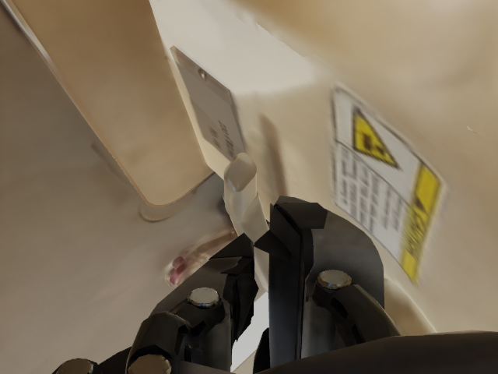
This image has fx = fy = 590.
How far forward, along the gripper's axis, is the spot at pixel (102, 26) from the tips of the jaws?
~1.2 in
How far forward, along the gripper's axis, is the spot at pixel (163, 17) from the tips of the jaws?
~1.5 in
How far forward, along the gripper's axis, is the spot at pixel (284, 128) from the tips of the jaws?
~0.4 in
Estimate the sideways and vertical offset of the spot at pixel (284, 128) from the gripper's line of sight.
right 0.3 in and up 1.7 in
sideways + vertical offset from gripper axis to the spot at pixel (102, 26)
left 2.0 in and up 2.8 in
